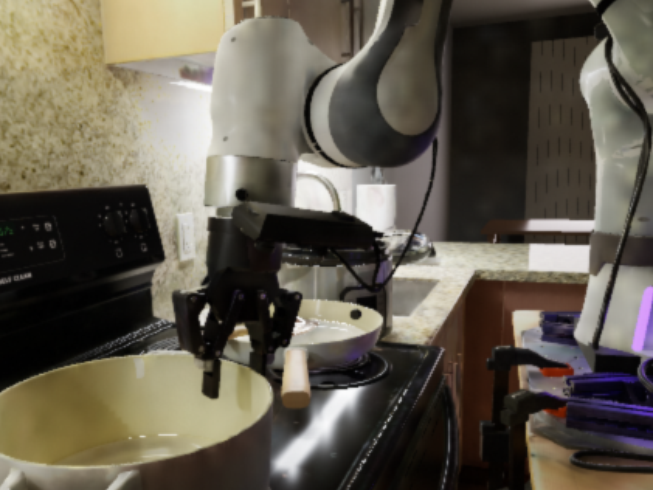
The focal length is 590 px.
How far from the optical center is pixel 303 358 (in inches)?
31.09

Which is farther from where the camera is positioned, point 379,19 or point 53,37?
point 53,37

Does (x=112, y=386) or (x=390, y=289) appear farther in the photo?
(x=390, y=289)

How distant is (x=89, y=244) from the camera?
3.216 ft

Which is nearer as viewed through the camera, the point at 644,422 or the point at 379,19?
the point at 379,19

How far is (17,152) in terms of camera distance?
3.199 feet

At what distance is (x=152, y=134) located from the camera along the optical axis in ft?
4.362

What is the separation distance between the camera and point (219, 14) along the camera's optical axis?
1.081m

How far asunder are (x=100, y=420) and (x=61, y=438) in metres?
0.042

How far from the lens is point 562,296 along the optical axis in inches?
79.30

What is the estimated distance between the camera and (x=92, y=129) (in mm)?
1144

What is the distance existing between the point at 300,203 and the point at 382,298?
89.3cm

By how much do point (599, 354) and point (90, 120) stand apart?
96.9cm

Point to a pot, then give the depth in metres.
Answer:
(182, 470), 0.396 metres

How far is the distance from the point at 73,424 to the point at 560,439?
494mm

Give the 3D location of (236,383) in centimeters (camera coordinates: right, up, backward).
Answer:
(-9.1, -14.1, -58.5)

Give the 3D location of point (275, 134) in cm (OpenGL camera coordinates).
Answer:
(-4.7, 9.9, -53.4)

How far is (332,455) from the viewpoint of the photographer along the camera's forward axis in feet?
2.100
